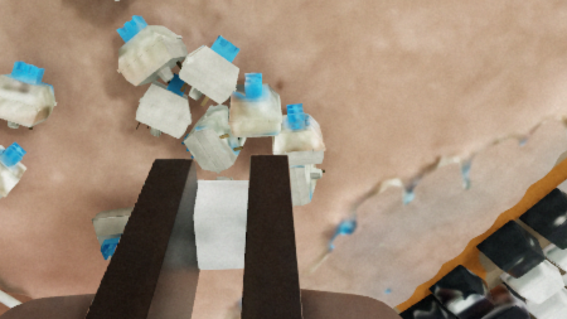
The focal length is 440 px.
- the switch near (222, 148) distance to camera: 12 centimeters
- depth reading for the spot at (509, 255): 16 centimeters
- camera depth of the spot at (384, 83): 13 centimeters
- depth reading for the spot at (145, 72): 11 centimeters
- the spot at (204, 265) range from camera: 8 centimeters
